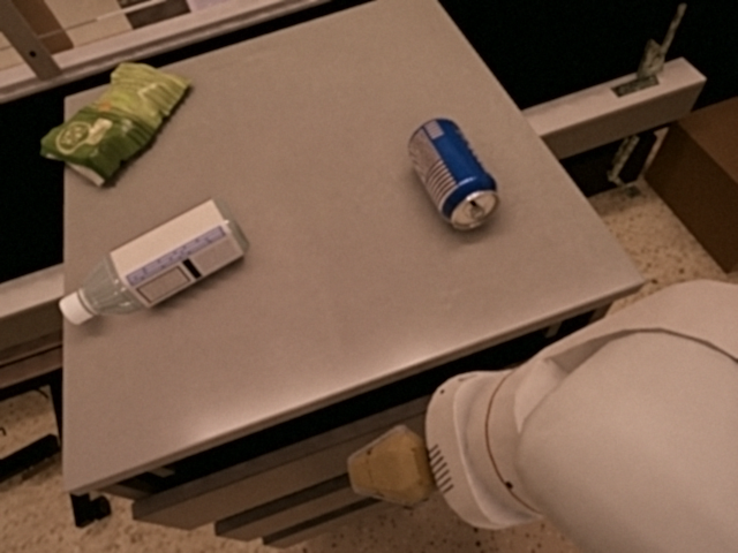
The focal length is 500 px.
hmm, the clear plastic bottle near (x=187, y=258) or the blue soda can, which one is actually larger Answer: the clear plastic bottle
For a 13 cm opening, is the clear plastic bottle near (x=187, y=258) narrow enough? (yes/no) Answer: yes
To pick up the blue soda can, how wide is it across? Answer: 6.4 cm
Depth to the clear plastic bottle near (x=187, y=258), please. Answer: 52.1 cm
